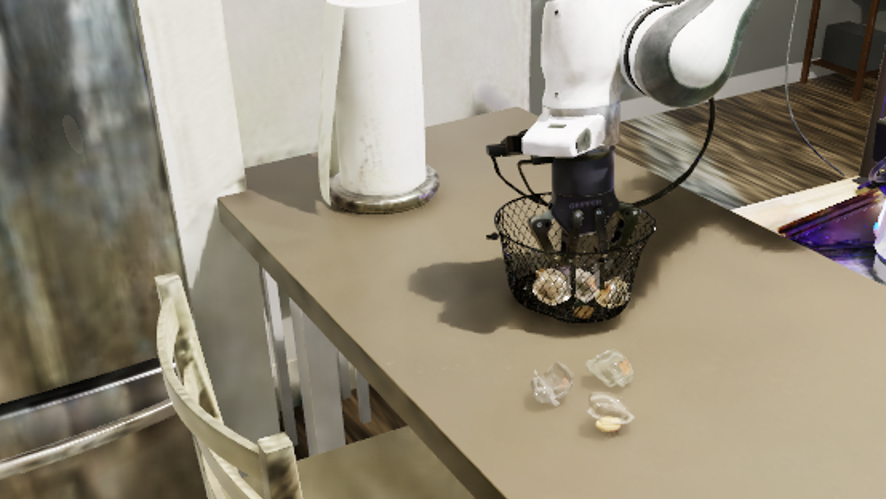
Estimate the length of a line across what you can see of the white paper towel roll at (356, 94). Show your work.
Actual span: about 15.1 cm
Endpoints: (319, 94), (421, 94)
Apparent span = 421 - 319 = 102 px
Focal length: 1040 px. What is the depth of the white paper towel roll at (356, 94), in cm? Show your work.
Depth = focal length * actual span / apparent span = 1040 * 15.1 / 102 = 154.0 cm
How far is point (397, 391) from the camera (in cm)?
119.3
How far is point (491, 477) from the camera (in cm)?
103.9
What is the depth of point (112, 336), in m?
1.645
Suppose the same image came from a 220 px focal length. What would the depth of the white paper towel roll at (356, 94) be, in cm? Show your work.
Depth = focal length * actual span / apparent span = 220 * 15.1 / 102 = 32.6 cm
